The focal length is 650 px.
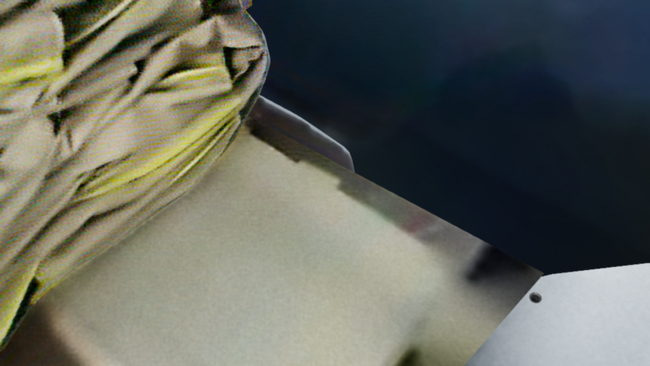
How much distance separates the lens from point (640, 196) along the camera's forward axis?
1.16 metres

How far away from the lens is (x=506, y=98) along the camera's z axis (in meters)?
1.32

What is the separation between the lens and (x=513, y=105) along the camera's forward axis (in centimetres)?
131.3

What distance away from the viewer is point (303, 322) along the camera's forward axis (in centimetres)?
62.1

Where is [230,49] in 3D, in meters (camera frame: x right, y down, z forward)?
(-0.091, -0.128, 0.622)

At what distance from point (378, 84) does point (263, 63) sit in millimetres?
769

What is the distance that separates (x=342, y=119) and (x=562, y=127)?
43.5 centimetres

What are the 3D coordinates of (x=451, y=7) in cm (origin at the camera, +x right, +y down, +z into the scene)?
(29.4, -40.7, 150.3)

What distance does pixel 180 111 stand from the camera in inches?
24.54

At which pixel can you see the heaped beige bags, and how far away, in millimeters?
(68,170), 573 millimeters

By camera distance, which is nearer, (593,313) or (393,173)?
(593,313)

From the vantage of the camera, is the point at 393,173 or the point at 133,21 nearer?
the point at 133,21

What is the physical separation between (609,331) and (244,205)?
40.1 centimetres

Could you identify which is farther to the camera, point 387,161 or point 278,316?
point 387,161

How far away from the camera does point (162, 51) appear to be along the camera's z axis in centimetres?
58.3

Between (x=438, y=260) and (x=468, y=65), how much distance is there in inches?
33.20

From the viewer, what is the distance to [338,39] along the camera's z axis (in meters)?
1.49

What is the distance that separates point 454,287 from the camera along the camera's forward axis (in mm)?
622
